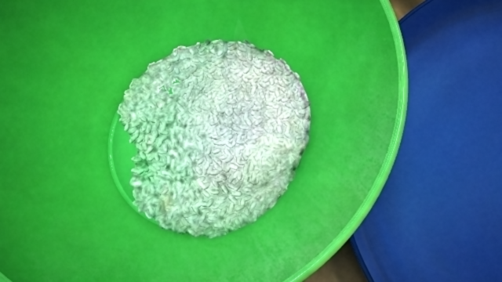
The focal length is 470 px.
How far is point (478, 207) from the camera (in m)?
0.195
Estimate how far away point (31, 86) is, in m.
0.193
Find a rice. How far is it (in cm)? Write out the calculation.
Position in the image: (243, 116)
Edges: (211, 121), (261, 116)
Size in the image = √((261 − 211)² + (121 − 116)²) = 50 px
Real size ≈ 2.3 cm
Distance = focal length × real size / size in the image = 470 × 2.3 / 50 = 21.6 cm
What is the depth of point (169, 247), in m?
0.189
